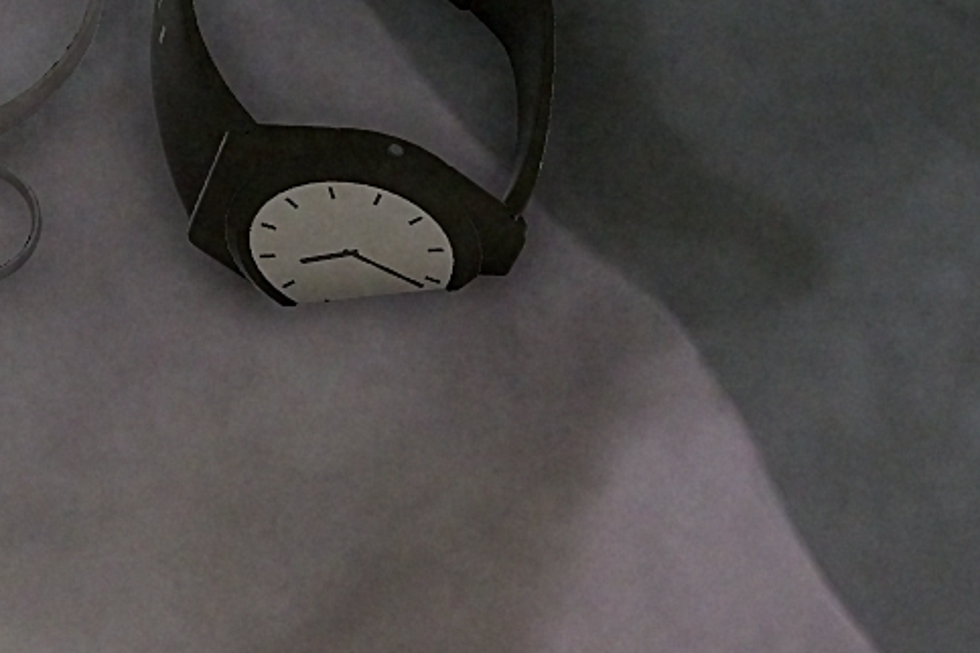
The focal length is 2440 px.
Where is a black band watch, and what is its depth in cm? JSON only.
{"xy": [384, 213], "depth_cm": 30.2}
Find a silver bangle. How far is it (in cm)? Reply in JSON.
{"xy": [1, 122], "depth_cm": 32.2}
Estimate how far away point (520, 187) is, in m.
0.307
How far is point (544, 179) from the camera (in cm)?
32.1
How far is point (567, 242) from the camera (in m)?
0.314
